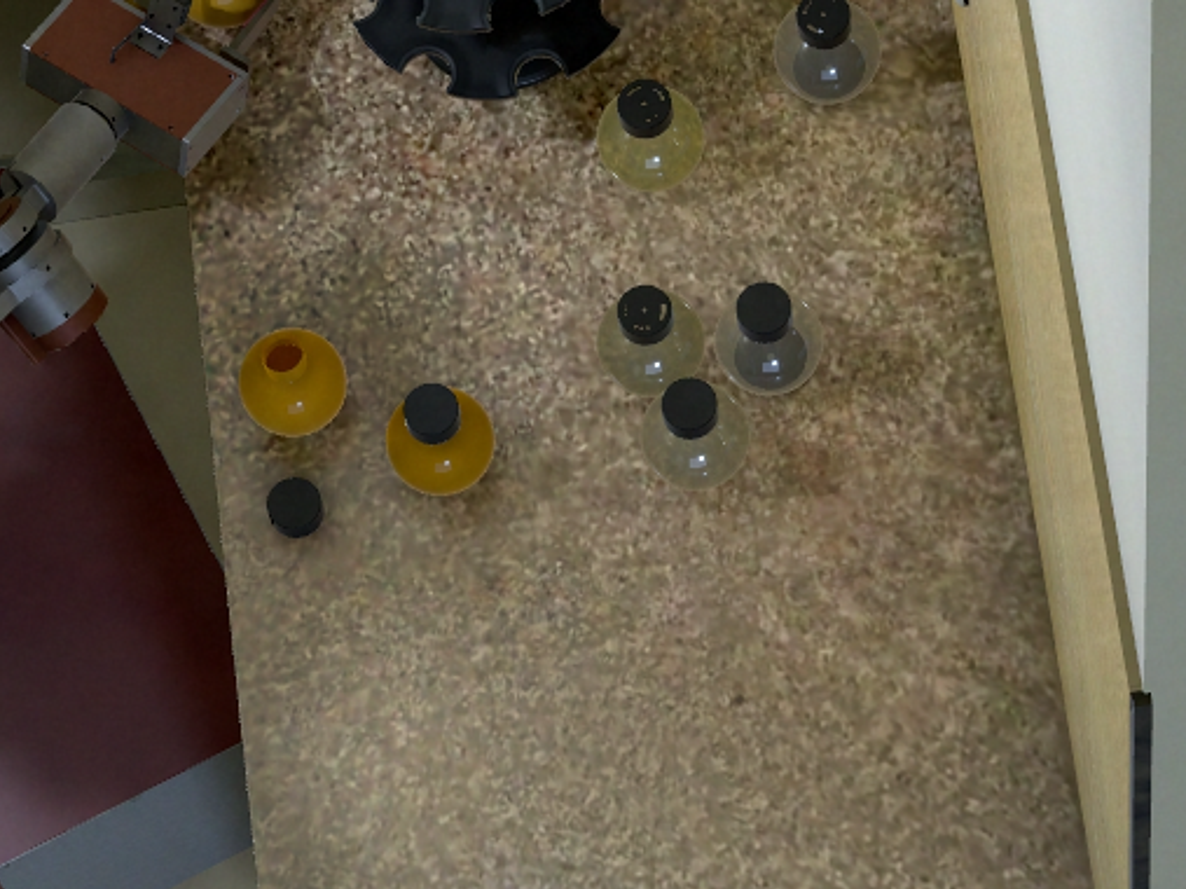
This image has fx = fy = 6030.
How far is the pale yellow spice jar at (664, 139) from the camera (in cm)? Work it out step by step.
True span ≈ 8.1 cm
Opposite edges: (596, 139), (703, 139)
Span in the image = 703 − 596 = 107 px
Distance = focal length × true span / span in the image = 6030 × 8.1 / 107 = 456.5 cm
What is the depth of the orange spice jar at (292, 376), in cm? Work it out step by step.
True span ≈ 8.2 cm
Opposite edges: (292, 327), (292, 437)
Span in the image = 437 − 327 = 110 px
Distance = focal length × true span / span in the image = 6030 × 8.2 / 110 = 449.5 cm
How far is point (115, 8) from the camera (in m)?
4.570
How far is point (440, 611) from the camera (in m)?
4.484
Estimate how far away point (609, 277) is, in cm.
456.1
